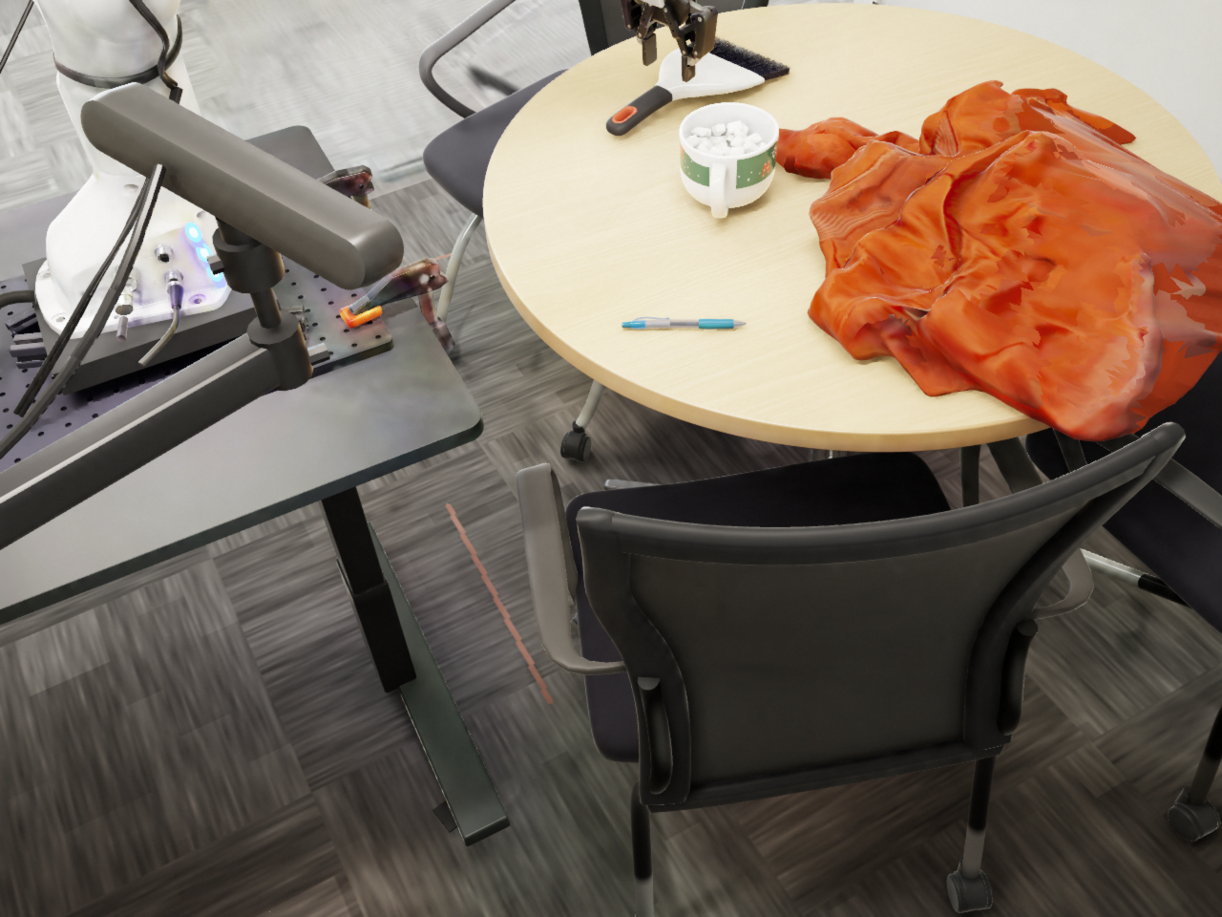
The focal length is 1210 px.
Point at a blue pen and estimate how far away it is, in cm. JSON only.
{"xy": [646, 325], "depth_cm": 132.9}
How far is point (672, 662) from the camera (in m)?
1.135
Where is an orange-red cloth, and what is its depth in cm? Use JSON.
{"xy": [1004, 192], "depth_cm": 126.9}
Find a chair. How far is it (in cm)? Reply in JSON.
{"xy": [725, 586], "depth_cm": 99.2}
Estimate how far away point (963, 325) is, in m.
1.221
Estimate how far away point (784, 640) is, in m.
1.122
